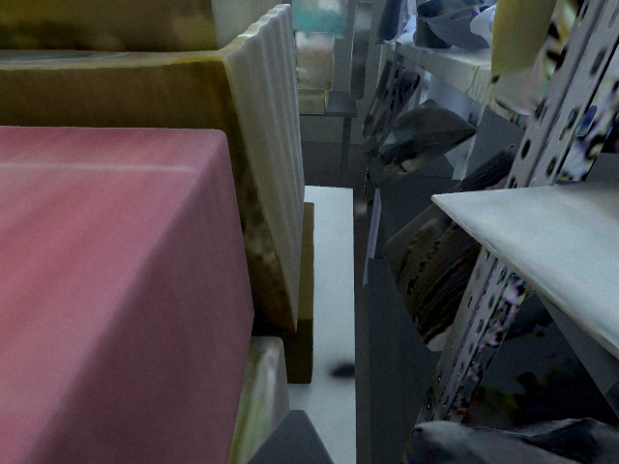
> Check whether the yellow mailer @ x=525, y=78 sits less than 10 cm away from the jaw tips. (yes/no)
No.
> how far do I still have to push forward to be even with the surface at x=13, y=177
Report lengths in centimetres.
2.1 cm.
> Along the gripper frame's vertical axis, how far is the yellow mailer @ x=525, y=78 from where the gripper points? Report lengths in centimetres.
12.8 cm up.
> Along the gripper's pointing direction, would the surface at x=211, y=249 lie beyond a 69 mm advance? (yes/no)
No.
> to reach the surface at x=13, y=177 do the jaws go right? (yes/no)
No.
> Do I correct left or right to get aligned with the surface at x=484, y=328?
Right.
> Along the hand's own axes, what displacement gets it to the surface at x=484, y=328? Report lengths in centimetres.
12.9 cm right, 3.3 cm down, 14.5 cm forward.
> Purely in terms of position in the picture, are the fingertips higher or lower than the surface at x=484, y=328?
Lower.
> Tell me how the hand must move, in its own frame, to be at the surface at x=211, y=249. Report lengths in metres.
0.032 m left, 0.043 m up, 0.035 m forward.
